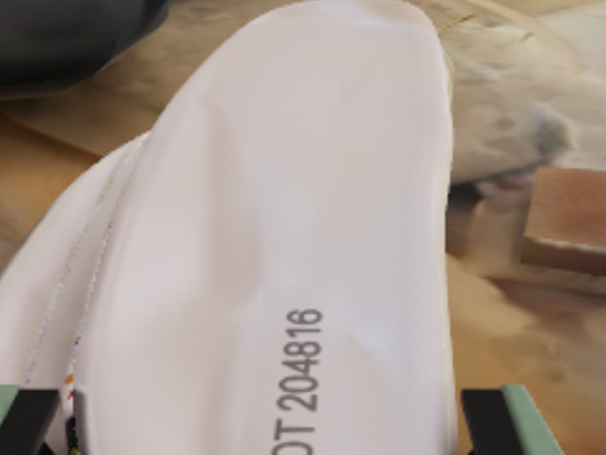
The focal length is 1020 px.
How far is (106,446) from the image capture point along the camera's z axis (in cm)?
19.6

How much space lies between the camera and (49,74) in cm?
36.5

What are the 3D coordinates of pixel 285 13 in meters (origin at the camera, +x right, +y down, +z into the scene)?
(-0.007, -0.082, 0.396)

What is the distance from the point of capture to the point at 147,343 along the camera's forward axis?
0.746ft

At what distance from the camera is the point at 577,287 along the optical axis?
0.317m

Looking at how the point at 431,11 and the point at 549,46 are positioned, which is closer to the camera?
the point at 549,46

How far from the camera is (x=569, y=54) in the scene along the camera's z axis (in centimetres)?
47.8

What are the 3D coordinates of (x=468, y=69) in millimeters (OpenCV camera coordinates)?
(75, -71, 463)

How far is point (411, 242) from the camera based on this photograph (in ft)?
0.842

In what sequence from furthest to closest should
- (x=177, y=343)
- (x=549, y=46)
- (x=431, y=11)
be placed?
1. (x=431, y=11)
2. (x=549, y=46)
3. (x=177, y=343)

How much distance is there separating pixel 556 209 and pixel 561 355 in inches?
2.52

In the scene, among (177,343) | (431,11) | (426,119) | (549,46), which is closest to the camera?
(177,343)

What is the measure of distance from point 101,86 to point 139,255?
208 millimetres

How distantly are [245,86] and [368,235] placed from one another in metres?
0.095

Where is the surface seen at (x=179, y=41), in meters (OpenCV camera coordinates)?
(-0.059, -0.089, 0.491)

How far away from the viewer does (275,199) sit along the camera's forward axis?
0.918 ft

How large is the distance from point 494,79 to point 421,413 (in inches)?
10.97

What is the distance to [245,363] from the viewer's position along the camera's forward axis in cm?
22.3

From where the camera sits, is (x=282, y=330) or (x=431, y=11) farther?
(x=431, y=11)

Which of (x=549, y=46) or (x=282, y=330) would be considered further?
(x=549, y=46)

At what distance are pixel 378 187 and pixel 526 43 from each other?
0.233m

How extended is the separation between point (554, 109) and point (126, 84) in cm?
18.3

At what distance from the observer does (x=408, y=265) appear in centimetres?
24.8
